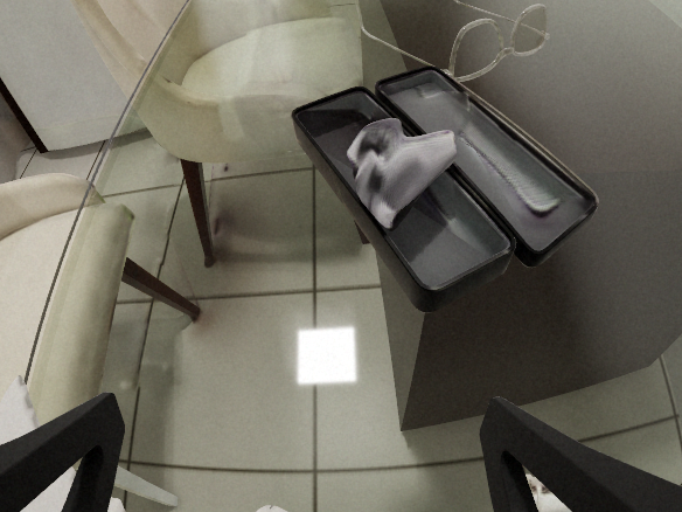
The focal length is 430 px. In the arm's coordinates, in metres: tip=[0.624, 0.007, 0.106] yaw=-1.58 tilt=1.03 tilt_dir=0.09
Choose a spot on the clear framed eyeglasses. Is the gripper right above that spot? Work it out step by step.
Clear framed eyeglasses: pixel (473, 46)
Spot straight below the gripper: (333, 465)
Error right in the image: about 0.125 m
Error up in the image: about 0.290 m
Image right, in the arm's axes = (cos(yaw), sin(yaw)) = (cos(-1.58), sin(-1.58)) = (-0.009, -1.000)
Image up, in the arm's axes = (-sin(yaw), cos(yaw)) = (1.000, -0.009)
Move = error right * image right + error up * image up = 0.125 * (-0.009, -1.000) + 0.290 * (1.000, -0.009) = (0.289, -0.128) m
New position = tip + move = (0.624, 0.007) + (0.289, -0.128) = (0.913, -0.121) m
Distance to move = sqrt(0.289^2 + (-0.128)^2) = 0.316 m
Lined up (within 0.02 m)? 0.316 >= 0.02, so no
